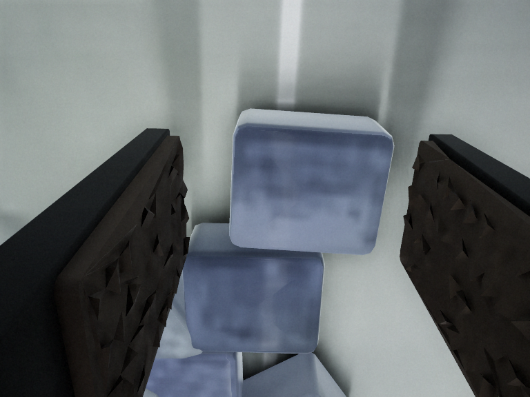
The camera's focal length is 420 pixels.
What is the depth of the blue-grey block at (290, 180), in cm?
8.4
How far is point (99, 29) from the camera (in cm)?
9.1
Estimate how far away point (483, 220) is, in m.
0.05
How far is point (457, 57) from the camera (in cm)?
9.2
